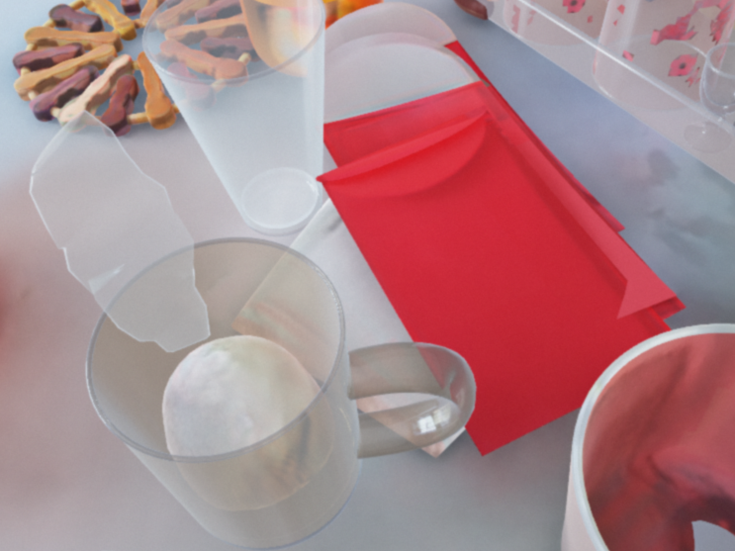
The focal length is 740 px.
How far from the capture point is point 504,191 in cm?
32.9

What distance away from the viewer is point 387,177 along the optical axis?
33.9 centimetres

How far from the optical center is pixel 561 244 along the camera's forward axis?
1.015 ft

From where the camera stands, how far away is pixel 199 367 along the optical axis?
226 millimetres

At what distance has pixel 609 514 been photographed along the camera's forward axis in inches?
10.59

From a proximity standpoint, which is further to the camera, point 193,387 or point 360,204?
point 360,204

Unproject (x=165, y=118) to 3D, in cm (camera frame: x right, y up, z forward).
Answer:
(-11.6, 9.1, 42.4)

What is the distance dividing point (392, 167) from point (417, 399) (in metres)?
0.11

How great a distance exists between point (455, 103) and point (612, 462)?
0.626ft

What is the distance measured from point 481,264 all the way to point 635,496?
106 millimetres

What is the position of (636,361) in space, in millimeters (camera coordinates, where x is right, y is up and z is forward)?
(81, -26, 221)

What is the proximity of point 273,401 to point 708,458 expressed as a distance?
163 millimetres

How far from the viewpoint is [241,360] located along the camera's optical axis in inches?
8.96

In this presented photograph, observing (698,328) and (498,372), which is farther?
(498,372)

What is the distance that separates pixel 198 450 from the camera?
0.22m

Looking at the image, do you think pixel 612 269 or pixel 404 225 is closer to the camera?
pixel 612 269

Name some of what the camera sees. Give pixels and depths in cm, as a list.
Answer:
- clear plastic tray (572, 46): 40.3 cm
- translucent plastic bag (127, 269): 22.0 cm

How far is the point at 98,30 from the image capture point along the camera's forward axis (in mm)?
490
